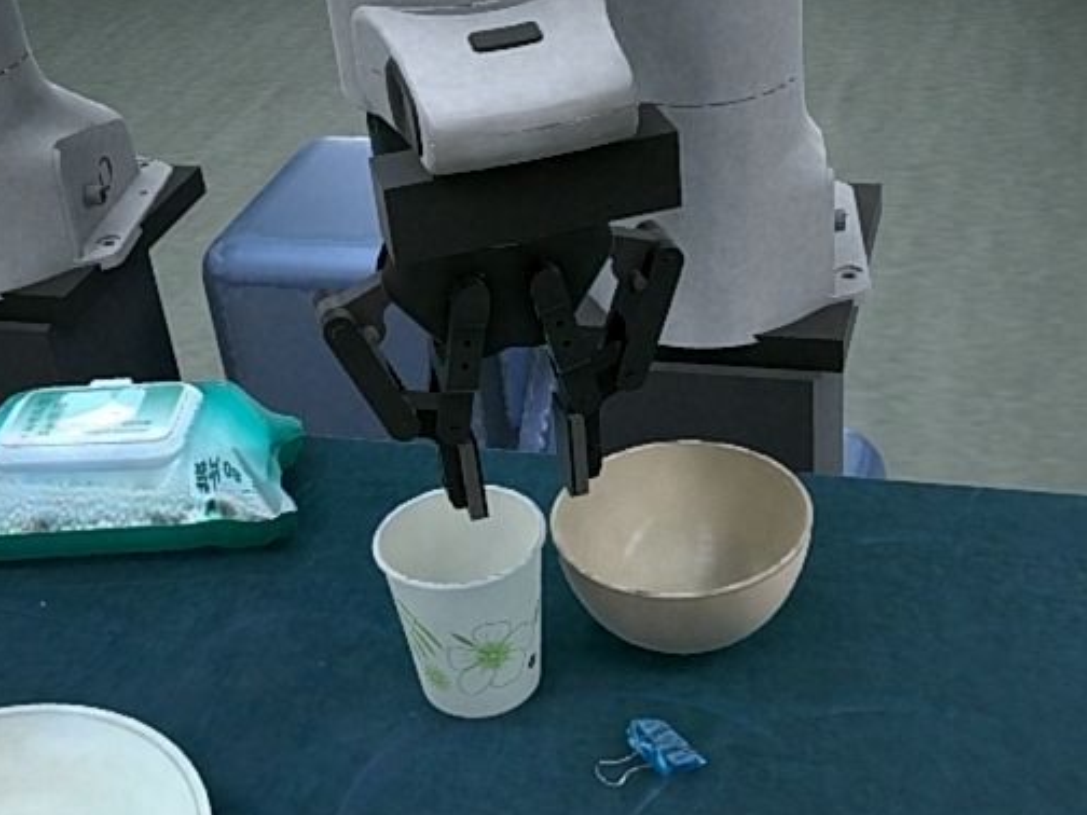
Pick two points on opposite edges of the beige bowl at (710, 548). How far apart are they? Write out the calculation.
Actual size ≈ 11.0 cm
Edge pixels: (554, 546), (808, 546)
Size in the image = 808 - 554 = 254 px
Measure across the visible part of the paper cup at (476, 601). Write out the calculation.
Actual size ≈ 6.3 cm
Edge pixels: (395, 601), (541, 601)
Size in the image = 541 - 395 = 146 px
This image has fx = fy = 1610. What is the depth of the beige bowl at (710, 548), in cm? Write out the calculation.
Depth = focal length · actual size / size in the image = 1610 · 11.0 / 254 = 69.7 cm
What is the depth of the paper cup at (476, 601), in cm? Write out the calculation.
Depth = focal length · actual size / size in the image = 1610 · 6.3 / 146 = 69.5 cm
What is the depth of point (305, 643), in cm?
76.1
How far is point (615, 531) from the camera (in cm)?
76.6
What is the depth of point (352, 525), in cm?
83.7
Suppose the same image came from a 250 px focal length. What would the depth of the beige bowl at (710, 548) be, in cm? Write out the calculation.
Depth = focal length · actual size / size in the image = 250 · 11.0 / 254 = 10.8 cm
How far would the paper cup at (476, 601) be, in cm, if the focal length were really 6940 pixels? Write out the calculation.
Depth = focal length · actual size / size in the image = 6940 · 6.3 / 146 = 299.5 cm
